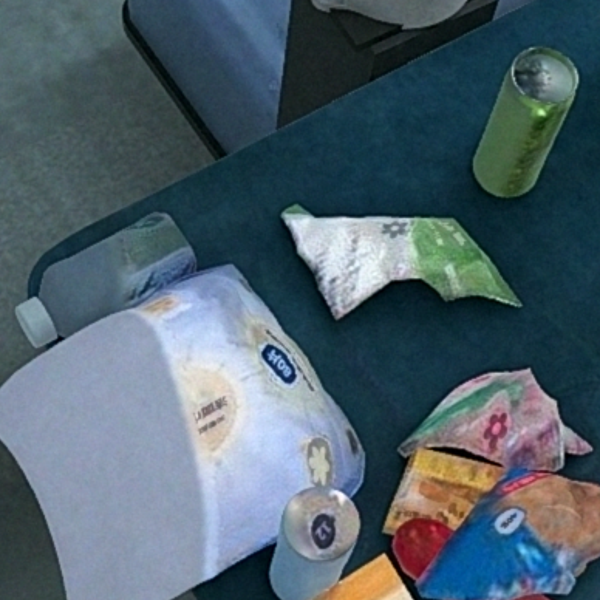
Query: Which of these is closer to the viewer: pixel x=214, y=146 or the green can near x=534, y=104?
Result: The green can near x=534, y=104.
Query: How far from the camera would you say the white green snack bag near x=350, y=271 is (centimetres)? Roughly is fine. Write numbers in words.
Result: One hundred eight centimetres.
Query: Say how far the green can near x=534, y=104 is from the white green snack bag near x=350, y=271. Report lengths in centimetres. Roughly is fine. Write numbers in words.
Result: Twenty centimetres.
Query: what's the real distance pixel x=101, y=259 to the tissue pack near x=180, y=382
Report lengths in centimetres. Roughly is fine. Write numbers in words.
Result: Thirteen centimetres.
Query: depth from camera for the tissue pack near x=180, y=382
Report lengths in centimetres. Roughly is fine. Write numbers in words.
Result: Ninety-seven centimetres.
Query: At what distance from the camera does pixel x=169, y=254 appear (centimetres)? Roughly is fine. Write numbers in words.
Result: One hundred four centimetres.
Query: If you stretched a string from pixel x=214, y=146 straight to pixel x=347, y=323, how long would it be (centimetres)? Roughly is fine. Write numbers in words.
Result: Seventy-seven centimetres.
